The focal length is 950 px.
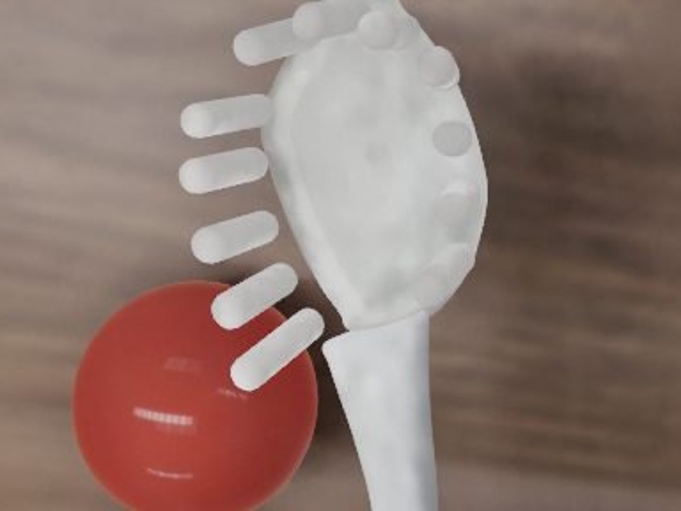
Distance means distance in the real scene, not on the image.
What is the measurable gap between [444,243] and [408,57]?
0.026 metres

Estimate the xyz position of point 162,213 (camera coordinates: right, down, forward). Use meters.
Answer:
(-0.037, -0.009, 0.201)

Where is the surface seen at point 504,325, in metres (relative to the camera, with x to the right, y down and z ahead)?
(0.034, 0.015, 0.195)

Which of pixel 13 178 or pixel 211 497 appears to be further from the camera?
pixel 13 178

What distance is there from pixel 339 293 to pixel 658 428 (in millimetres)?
94

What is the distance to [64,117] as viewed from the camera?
0.657 feet

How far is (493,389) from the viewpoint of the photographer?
0.197 m

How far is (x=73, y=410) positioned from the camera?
0.563 ft

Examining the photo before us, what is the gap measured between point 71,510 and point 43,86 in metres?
0.093

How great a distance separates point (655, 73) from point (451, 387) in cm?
7.6

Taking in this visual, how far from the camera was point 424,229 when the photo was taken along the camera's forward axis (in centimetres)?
13.6

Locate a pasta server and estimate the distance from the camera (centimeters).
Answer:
[371,226], 13.8 centimeters

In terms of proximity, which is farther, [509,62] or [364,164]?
[509,62]

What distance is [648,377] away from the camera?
19.3 cm

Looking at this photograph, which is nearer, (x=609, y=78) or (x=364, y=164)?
(x=364, y=164)

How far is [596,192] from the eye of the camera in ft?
0.620

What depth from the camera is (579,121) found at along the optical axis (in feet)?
0.615

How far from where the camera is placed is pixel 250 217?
132 mm
